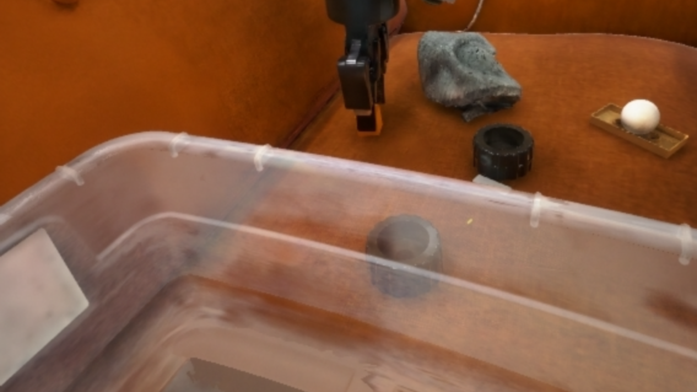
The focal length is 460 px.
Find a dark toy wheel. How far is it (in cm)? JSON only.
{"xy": [509, 154], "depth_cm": 43.3}
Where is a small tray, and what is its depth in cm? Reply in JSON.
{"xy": [664, 148], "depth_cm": 47.0}
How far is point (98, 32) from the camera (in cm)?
33.5
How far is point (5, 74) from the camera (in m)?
0.277
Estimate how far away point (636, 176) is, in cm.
44.0
